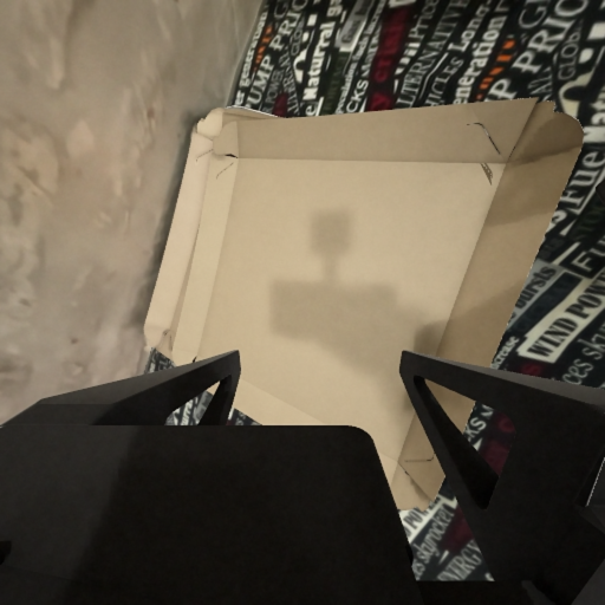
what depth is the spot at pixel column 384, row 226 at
It's about 24.1 centimetres away.

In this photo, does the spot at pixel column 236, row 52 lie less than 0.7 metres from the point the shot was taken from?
yes

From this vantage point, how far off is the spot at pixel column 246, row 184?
Roughly 31.9 centimetres.

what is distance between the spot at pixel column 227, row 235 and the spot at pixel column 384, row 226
It comes to 23.4 centimetres.

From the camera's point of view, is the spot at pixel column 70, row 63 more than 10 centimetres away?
yes

